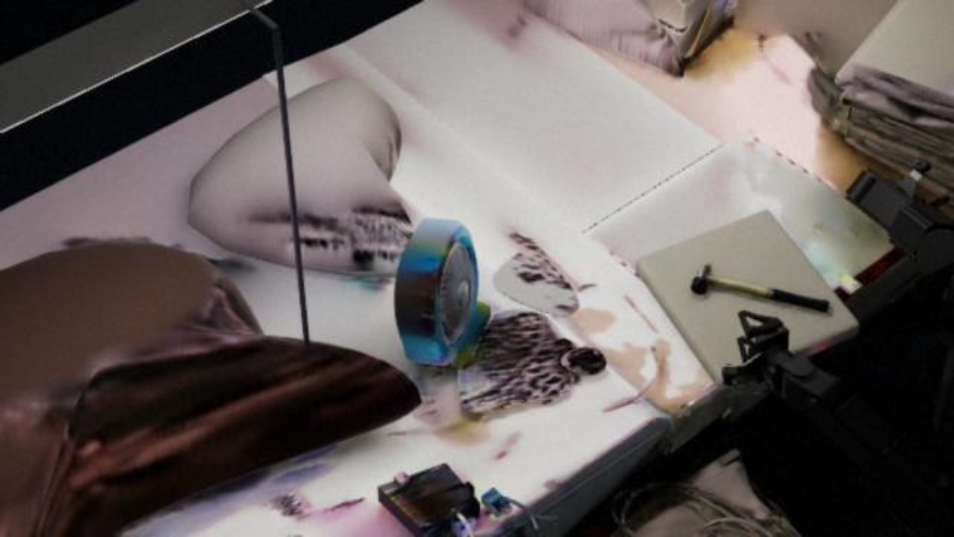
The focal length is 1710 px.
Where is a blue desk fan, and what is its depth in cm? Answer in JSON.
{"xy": [438, 331], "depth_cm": 319.8}
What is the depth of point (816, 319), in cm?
338.4
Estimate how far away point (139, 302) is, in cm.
304.0
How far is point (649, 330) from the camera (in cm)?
341.3
